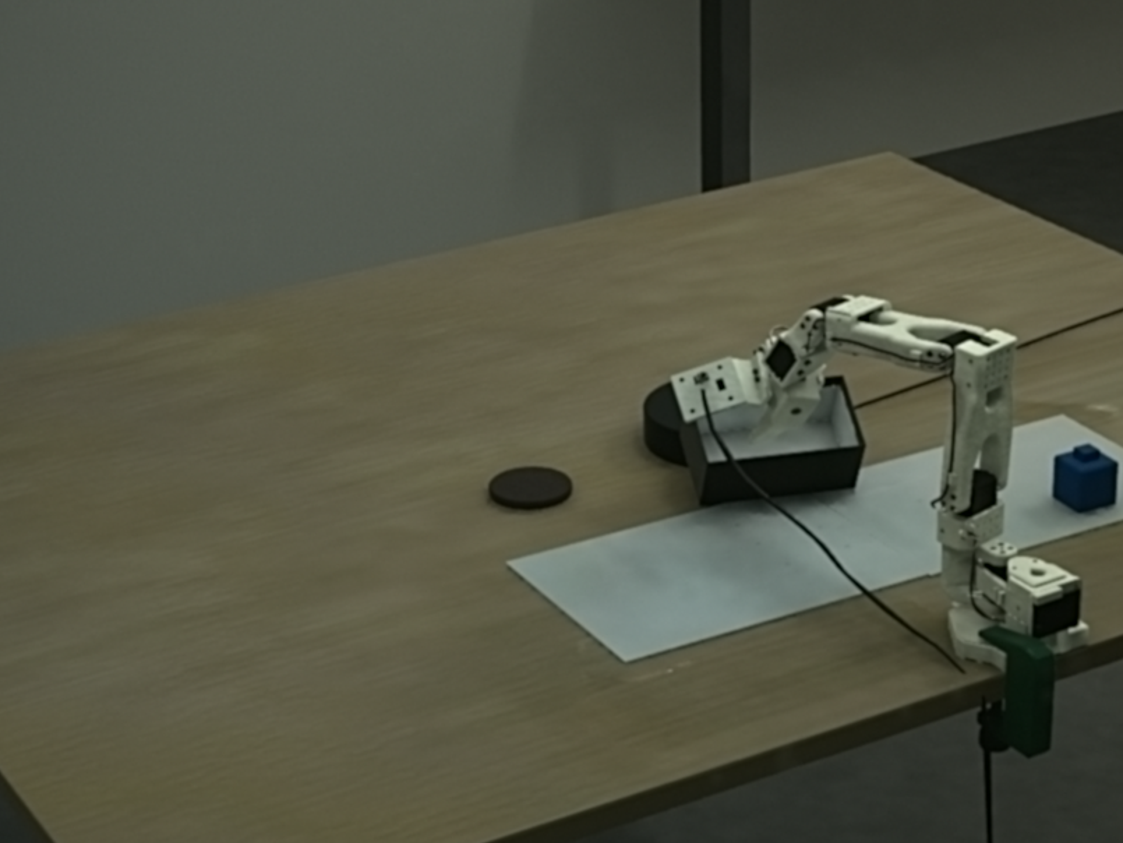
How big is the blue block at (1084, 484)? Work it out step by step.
Actual size: about 6.2 cm
Opposite edges: (1083, 513), (1087, 443)
Size in pixels = sqrt((1087 - 1083)^2 + (513 - 443)^2) = 70 px
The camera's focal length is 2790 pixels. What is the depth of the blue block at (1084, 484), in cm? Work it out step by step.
Distance = focal length * actual size / size in pixels = 2790 * 6.2 / 70 = 247.1 cm
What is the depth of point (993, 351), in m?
2.189
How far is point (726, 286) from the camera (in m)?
3.011
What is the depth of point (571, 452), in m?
2.639
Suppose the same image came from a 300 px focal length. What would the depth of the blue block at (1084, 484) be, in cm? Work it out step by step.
Distance = focal length * actual size / size in pixels = 300 * 6.2 / 70 = 26.6 cm
